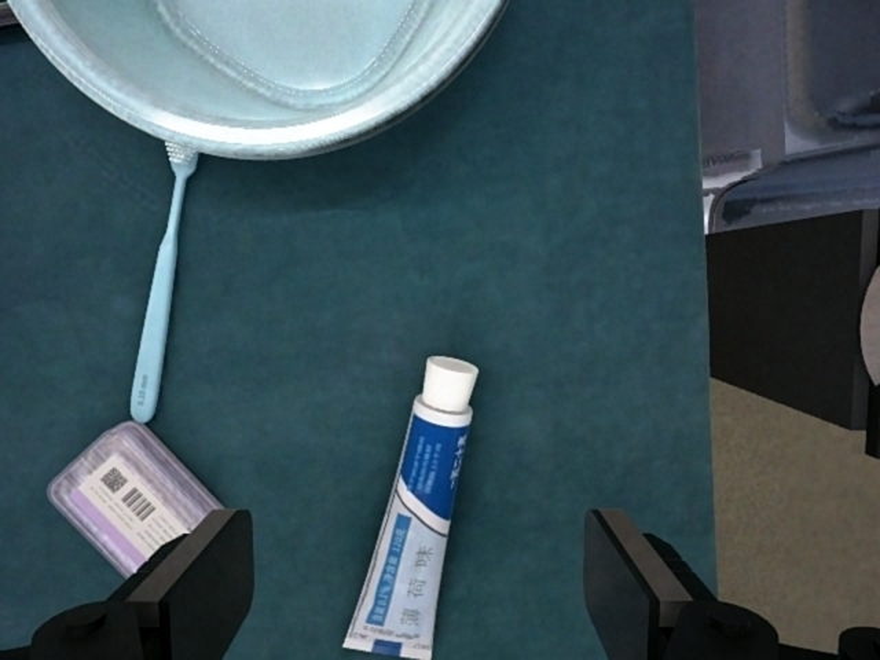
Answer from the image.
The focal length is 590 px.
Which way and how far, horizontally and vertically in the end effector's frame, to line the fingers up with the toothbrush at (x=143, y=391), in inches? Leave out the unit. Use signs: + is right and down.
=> (-7.1, 0.7)
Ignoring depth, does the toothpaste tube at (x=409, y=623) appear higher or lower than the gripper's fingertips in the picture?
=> lower
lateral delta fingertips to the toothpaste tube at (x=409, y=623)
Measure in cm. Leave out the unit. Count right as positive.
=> -1.5
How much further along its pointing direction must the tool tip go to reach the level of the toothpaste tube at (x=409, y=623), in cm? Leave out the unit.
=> 23.6
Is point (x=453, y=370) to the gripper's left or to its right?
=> right
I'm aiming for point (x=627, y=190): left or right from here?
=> right
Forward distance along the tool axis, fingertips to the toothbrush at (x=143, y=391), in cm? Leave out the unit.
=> 24.5
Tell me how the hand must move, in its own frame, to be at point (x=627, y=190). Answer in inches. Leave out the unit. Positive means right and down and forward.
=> (4.7, -4.2, 9.9)
